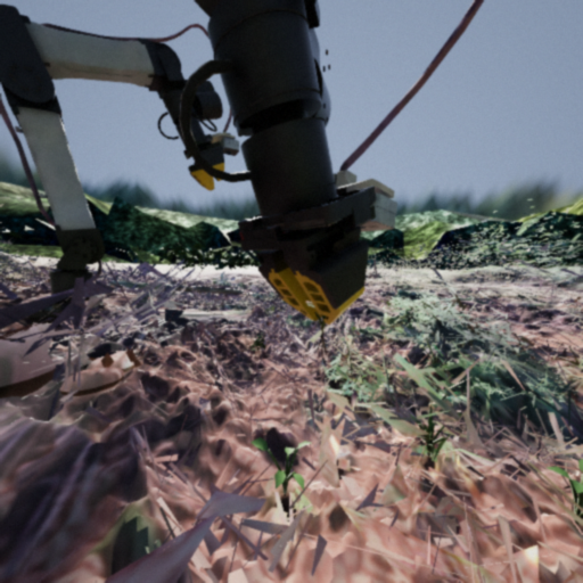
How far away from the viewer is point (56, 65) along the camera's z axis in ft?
1.311

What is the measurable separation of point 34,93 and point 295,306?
0.554m

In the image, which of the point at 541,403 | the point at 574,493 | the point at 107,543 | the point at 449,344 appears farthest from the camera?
the point at 449,344

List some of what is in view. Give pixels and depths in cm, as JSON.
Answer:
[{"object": "small green weed", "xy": [577, 499], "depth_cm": 13.0}, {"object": "tiny green weed", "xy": [279, 474], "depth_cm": 13.4}, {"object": "low leafy plant", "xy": [452, 310], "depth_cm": 36.3}]

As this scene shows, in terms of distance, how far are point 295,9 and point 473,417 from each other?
31.2cm

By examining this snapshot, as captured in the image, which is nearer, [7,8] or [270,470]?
[270,470]

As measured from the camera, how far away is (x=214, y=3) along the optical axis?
137 millimetres

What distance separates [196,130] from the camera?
545mm

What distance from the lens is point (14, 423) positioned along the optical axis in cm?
14.8

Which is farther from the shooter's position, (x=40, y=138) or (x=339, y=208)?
(x=40, y=138)

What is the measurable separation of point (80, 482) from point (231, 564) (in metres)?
0.094

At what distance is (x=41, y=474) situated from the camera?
5.00 inches

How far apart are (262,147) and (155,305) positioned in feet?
0.922

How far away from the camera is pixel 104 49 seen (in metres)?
0.433

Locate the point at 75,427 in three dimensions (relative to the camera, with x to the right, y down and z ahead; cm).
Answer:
(-14.4, 9.1, 15.5)

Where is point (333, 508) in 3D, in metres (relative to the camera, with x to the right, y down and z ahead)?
(0.026, 0.134, 0.144)

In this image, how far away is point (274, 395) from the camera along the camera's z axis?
26.4cm

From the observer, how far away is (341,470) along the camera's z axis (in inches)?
7.03
